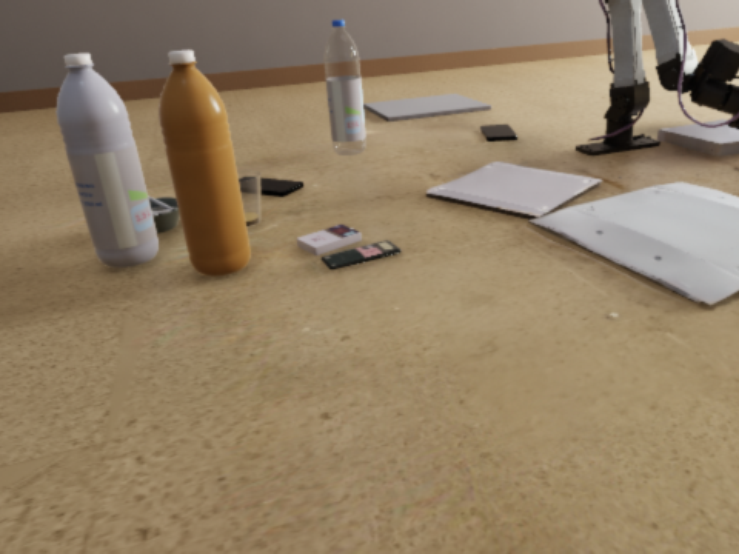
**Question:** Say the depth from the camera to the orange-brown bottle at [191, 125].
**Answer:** 832 mm

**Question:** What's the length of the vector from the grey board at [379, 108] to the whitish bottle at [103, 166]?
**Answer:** 1298 mm

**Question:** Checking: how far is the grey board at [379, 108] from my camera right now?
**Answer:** 2072 mm

